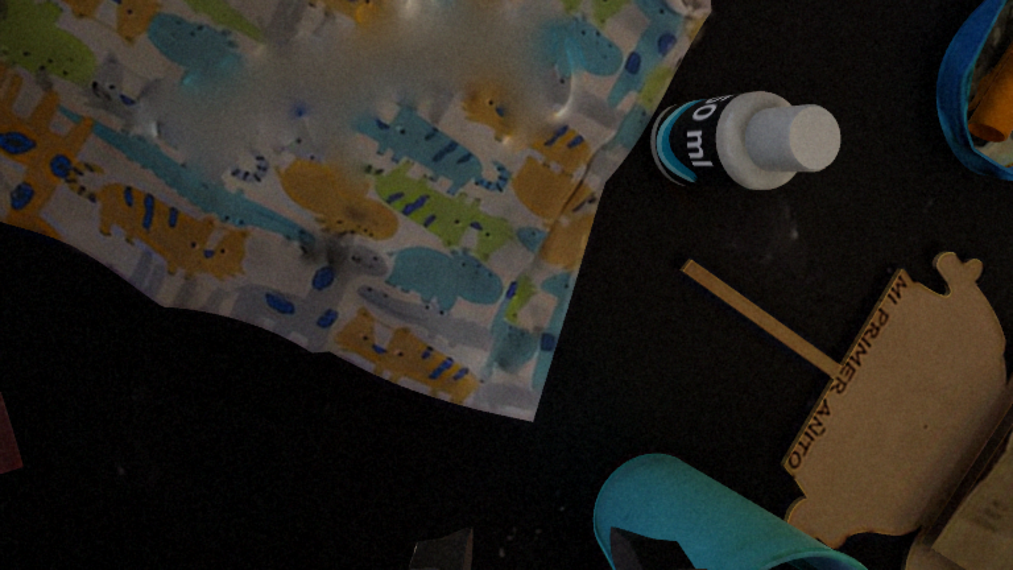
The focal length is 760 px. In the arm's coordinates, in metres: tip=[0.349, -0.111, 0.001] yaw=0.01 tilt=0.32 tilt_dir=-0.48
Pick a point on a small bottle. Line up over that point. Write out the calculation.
Small bottle: pixel (693, 148)
Where the gripper would land: (464, 430)
Gap right in the image ≈ 0.081 m
Gap up in the image ≈ 0.115 m
Image right, in the arm's axes = (cos(yaw), sin(yaw)) = (cos(0.01), sin(0.01)) = (1.000, 0.010)
Image up, in the arm's axes = (-sin(yaw), cos(yaw)) = (-0.010, 1.000)
Move = gap right × image right + gap up × image up = 0.081 × (1.000, 0.010) + 0.115 × (-0.010, 1.000) = (0.080, 0.116) m
Target = tip + move = (0.349, -0.111) + (0.080, 0.116) = (0.429, 0.005) m
Distance to move = √(0.080² + 0.116²) = 0.141 m
Already lined up (within 0.02 m)? 0.141 ≥ 0.02, so no
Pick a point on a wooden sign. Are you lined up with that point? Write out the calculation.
Wooden sign: pixel (910, 409)
Where the gripper would land: (464, 430)
Gap right in the image ≈ 0.226 m
Gap up in the image ≈ -0.010 m (measured in the arm's xy plane; from this camera angle, the point appears above the landing spot)
Image right, in the arm's axes = (cos(yaw), sin(yaw)) = (cos(0.01), sin(0.01)) = (1.000, 0.010)
Image up, in the arm's axes = (-sin(yaw), cos(yaw)) = (-0.010, 1.000)
Move = gap right × image right + gap up × image up = 0.226 × (1.000, 0.010) + (-0.010) × (-0.010, 1.000) = (0.226, -0.008) m
Target = tip + move = (0.349, -0.111) + (0.226, -0.008) = (0.575, -0.119) m
Distance to move = √(0.226² + (-0.008)²) = 0.226 m
Lined up (within 0.02 m)? 0.226 ≥ 0.02, so no
